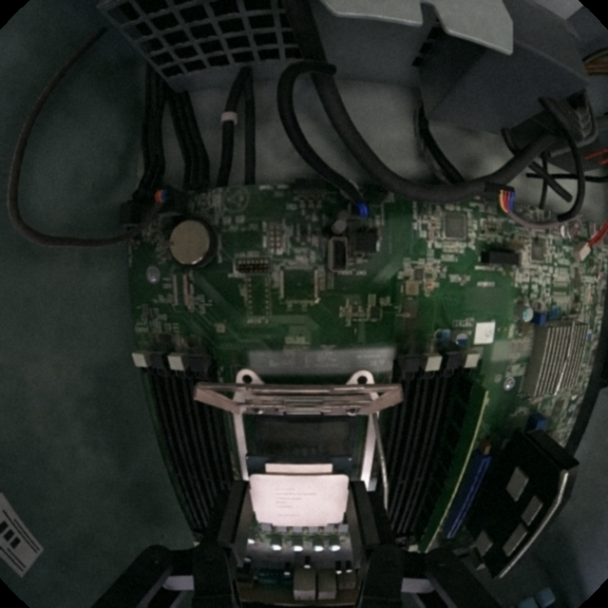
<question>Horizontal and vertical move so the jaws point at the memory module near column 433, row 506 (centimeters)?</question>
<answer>7.9cm right; 3.4cm down.</answer>
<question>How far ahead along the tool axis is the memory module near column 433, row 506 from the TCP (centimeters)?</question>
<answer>1.2cm.</answer>
